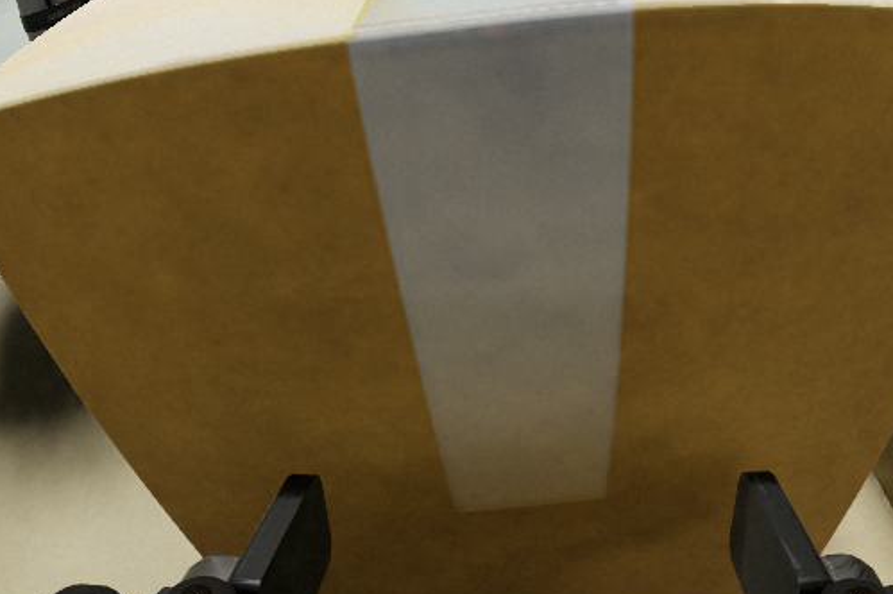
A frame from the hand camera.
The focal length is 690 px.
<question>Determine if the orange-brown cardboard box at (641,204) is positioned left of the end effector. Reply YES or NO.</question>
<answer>NO</answer>
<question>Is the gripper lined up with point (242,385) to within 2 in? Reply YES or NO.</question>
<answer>NO</answer>
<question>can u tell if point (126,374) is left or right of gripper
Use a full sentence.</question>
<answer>To bring the tool in line with point (126,374), nudge it left.</answer>
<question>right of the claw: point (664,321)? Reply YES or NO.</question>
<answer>YES</answer>
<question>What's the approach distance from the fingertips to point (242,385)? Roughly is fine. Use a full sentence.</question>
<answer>In the pointing direction, the distance still to close between the jaws and point (242,385) is 2 cm.</answer>
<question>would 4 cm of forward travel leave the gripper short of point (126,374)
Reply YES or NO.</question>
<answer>NO</answer>
